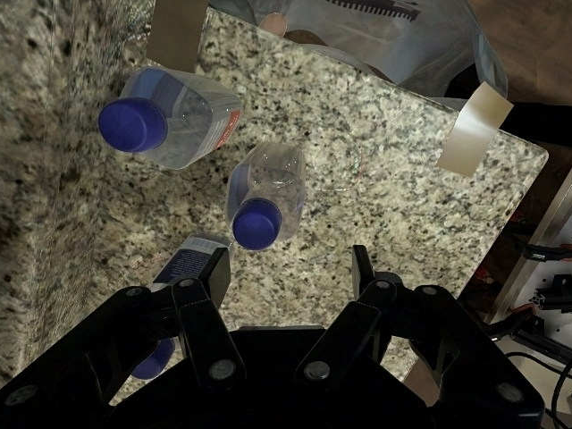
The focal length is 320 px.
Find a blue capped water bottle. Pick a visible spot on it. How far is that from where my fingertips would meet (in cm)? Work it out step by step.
Where the fingertips would meet: pixel (292, 258), depth ≈ 18.5 cm
Blue capped water bottle: pixel (280, 173), depth ≈ 23.5 cm
Ahead = object depth - fingertip depth = 23.5 - 18.5 = 5.0 cm
Right of the fingertips ≈ -1.2 cm
Down from the fingertips ≈ -5.6 cm
Total distance = sqrt(ahead^2 + right^2 + down^2) = sqrt(5.0^2 + (-1.2)^2 + (-5.6)^2) = 7.6 cm
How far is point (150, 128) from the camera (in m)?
0.18
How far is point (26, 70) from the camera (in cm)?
22.3
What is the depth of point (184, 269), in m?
0.31
